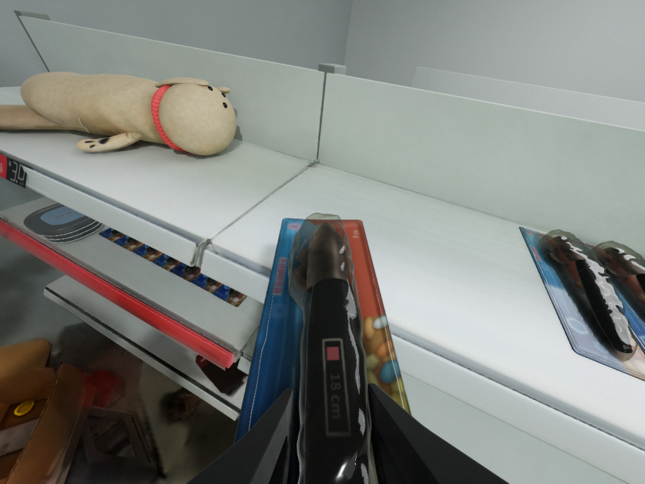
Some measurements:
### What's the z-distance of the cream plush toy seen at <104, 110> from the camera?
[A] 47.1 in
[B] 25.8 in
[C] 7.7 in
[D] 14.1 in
[D] 14.1 in

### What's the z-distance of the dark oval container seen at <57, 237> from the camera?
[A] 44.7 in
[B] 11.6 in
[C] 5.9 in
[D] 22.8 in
[D] 22.8 in

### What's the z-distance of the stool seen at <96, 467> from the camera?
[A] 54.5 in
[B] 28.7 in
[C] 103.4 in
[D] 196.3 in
[B] 28.7 in

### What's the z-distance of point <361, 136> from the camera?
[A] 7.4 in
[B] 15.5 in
[B] 15.5 in

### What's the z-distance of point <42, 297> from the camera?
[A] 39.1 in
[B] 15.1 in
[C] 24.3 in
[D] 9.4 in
[A] 39.1 in

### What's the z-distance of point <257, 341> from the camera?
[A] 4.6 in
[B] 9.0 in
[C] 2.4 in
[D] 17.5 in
[A] 4.6 in

